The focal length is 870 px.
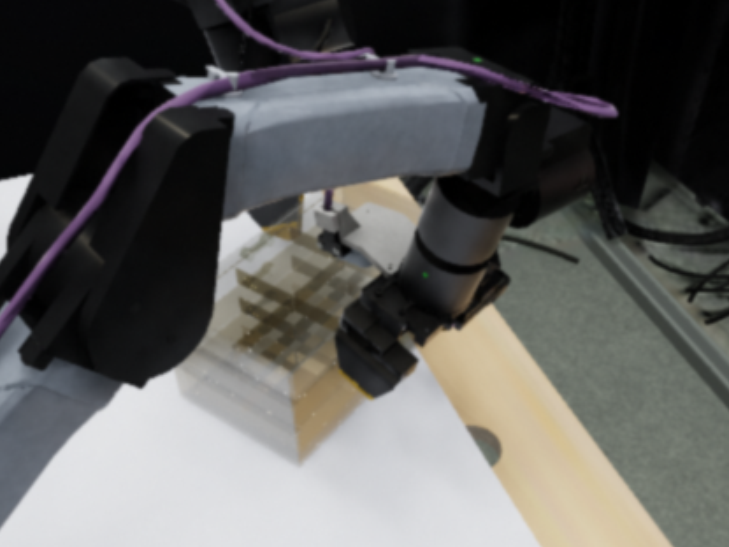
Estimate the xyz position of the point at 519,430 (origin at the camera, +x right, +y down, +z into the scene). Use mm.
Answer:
(129, 131, 726)

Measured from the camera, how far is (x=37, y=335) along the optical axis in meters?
0.380

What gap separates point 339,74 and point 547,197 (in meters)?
0.195

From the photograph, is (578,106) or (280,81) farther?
(578,106)

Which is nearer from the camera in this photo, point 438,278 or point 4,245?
point 438,278

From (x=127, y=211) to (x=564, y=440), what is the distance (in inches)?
18.46

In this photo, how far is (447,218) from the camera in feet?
1.845

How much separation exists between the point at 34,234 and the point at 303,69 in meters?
0.150

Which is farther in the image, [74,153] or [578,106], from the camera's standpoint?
[578,106]

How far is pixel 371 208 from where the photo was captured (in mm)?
691

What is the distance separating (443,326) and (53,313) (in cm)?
31.4

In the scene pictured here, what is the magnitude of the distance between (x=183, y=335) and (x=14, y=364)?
7.5 cm

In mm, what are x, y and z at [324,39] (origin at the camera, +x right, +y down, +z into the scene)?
(-34, -195, 731)

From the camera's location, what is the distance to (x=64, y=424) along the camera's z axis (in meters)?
0.411

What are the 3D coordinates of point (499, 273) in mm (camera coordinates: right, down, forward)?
(104, 0, 670)

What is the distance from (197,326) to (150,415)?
344 mm

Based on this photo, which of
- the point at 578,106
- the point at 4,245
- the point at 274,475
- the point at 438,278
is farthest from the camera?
the point at 4,245

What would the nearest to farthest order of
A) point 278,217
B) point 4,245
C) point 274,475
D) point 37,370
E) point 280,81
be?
point 37,370, point 280,81, point 274,475, point 278,217, point 4,245

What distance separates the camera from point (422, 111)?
1.536 ft

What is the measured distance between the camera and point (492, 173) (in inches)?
20.73

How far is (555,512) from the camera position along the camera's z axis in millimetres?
663

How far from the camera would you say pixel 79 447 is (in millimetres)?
700

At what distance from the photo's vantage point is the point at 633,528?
65.0 cm
